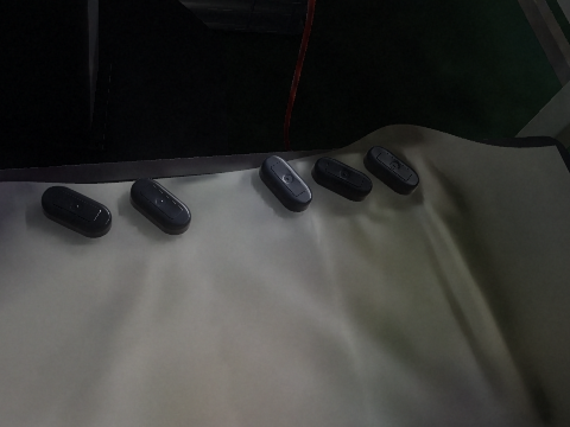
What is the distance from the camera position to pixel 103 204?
50.5cm

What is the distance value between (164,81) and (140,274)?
1.687ft

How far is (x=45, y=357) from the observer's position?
0.44 meters

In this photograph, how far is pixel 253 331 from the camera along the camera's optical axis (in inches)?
19.14

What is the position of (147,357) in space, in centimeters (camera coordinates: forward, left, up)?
(45.6, 10.0, -10.5)

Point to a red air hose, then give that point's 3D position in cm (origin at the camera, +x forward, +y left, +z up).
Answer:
(285, 136), at (108.9, -0.1, 13.3)

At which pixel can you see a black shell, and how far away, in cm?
[276, 174], 54.5 cm

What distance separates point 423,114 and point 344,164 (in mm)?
883

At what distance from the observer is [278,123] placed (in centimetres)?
128.3

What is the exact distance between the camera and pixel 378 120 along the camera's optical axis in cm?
135.6

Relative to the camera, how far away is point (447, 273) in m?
0.56

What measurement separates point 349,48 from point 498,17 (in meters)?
0.47

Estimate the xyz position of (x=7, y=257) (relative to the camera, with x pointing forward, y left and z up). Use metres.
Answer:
(0.465, 0.206, -0.033)

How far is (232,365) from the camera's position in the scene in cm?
46.9

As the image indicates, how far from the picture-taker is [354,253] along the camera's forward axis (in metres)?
0.54

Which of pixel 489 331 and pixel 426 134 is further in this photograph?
pixel 426 134

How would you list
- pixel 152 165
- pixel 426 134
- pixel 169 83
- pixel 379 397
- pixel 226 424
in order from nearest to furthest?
pixel 226 424 < pixel 379 397 < pixel 152 165 < pixel 426 134 < pixel 169 83

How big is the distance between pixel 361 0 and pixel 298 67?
69.7cm

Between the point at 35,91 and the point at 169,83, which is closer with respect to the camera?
the point at 35,91
